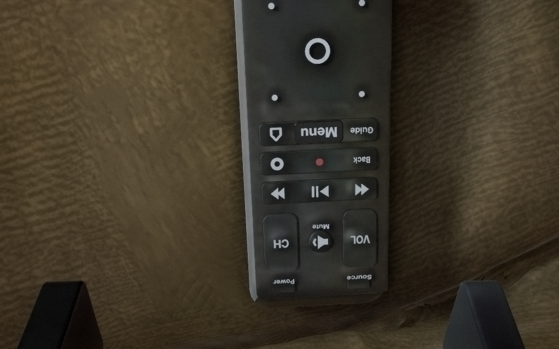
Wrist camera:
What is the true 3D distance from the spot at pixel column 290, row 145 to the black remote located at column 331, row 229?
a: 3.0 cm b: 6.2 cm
a
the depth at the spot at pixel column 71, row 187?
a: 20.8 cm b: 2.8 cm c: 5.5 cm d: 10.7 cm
a
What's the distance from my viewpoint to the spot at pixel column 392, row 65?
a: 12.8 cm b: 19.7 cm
b
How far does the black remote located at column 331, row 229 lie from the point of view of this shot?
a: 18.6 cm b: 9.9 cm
a
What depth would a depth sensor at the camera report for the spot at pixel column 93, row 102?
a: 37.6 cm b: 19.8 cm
b
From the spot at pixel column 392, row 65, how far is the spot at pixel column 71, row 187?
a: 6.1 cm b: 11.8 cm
b
